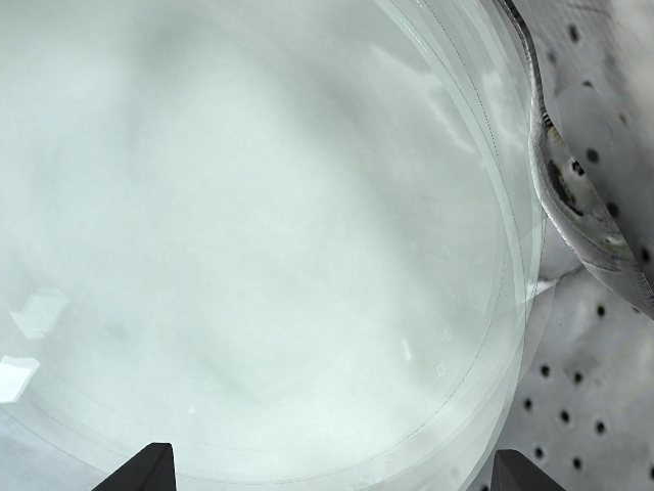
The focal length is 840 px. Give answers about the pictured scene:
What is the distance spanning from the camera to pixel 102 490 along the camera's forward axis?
0.093m

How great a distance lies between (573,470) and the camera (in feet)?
0.825

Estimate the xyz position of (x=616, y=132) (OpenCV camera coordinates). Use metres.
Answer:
(0.072, -0.028, 0.210)

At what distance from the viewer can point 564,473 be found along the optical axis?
25.4 cm

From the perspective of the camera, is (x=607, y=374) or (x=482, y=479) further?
(x=482, y=479)

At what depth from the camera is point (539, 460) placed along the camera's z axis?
0.263m

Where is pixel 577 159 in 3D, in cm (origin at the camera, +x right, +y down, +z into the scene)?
(6.8, -2.3, 22.8)

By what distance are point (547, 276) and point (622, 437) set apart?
4.9cm

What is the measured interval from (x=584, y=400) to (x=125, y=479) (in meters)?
0.181

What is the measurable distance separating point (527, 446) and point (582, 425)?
0.079 feet

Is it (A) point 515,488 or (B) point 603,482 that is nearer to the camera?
(A) point 515,488

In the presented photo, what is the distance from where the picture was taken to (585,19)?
0.661 feet

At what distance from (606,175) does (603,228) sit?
0.103ft

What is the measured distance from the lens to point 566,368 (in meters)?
0.252

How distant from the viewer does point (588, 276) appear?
0.781 ft

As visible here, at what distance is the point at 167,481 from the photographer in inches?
4.27

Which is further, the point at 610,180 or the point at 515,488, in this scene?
the point at 610,180
